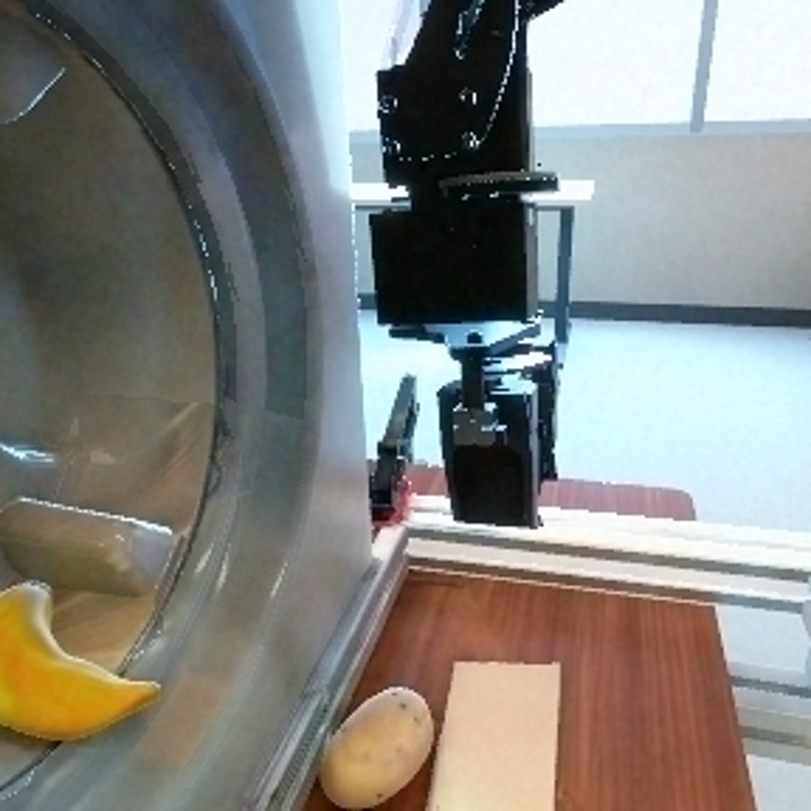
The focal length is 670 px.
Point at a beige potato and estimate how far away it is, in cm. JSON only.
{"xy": [395, 750], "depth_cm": 30.4}
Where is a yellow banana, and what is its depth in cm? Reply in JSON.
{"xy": [18, 696], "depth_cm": 21.3}
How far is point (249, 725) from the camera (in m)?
0.269
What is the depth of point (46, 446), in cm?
31.6
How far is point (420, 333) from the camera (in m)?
0.217
